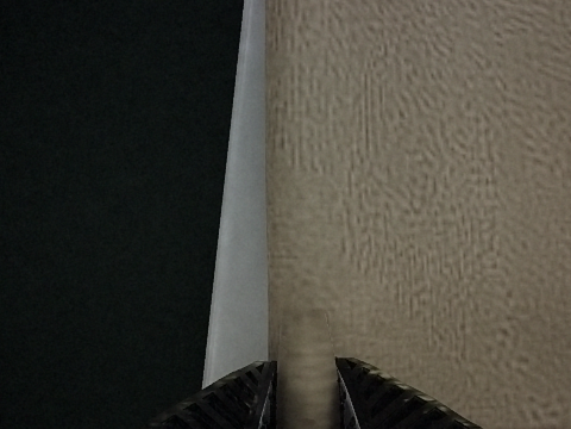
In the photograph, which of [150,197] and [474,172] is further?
[150,197]

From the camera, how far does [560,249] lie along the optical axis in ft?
0.474

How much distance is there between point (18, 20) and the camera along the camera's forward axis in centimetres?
63.8

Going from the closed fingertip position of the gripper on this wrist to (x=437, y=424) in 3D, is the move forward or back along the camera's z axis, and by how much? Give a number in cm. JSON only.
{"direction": "back", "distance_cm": 2.4}

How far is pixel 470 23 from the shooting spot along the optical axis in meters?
0.144

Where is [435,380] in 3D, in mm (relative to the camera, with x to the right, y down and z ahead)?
(33, 36, 131)

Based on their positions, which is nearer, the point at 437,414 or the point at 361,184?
the point at 437,414

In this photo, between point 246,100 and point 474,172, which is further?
point 246,100

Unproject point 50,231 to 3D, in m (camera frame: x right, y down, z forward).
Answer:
(-0.240, 0.018, 0.618)

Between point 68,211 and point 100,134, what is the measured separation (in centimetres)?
8.6

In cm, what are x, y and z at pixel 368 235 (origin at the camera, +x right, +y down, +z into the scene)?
(1.7, 0.4, 12.6)

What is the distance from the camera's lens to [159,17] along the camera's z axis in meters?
0.636

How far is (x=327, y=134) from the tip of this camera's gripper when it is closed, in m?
0.052

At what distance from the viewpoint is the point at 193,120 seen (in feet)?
2.052

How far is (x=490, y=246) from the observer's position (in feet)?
0.460

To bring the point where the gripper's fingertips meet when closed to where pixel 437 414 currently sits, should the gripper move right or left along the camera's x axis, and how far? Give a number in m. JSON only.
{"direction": "right", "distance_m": 0.019}

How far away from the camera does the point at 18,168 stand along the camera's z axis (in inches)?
24.56

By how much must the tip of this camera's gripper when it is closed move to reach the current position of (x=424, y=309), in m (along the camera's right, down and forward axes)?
(0.027, -0.010, 0.023)

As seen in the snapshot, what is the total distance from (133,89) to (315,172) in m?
0.543

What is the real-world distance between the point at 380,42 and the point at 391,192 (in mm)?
34

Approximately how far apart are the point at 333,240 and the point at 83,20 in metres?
0.599

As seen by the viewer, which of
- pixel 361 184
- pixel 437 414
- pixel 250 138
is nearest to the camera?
pixel 437 414

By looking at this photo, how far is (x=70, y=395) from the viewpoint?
0.603 metres

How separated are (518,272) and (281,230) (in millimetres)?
61

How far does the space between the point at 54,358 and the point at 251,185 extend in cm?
52.2

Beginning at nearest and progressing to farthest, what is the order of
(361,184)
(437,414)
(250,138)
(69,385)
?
1. (437,414)
2. (361,184)
3. (250,138)
4. (69,385)

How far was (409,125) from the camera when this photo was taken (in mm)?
137
